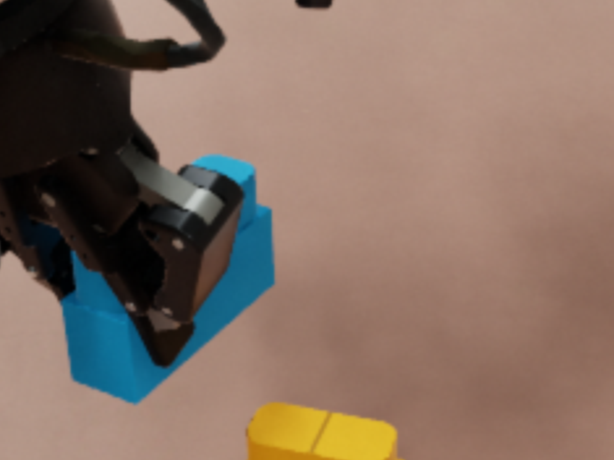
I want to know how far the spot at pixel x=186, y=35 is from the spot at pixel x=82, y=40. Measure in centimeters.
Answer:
roughly 68.2 centimetres
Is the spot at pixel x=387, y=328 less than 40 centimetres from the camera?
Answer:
No
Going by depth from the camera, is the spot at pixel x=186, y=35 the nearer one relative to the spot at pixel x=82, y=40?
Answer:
No
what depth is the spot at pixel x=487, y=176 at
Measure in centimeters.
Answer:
85.6 centimetres, roughly.
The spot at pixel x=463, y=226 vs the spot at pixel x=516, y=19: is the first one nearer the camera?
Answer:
Yes
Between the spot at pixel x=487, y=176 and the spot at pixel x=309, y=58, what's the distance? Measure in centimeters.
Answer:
Straight line: 20.9 centimetres.
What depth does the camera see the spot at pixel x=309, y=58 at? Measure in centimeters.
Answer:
Looks like 101.0 centimetres.
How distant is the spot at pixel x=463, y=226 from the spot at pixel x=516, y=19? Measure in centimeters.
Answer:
My estimate is 31.2 centimetres.
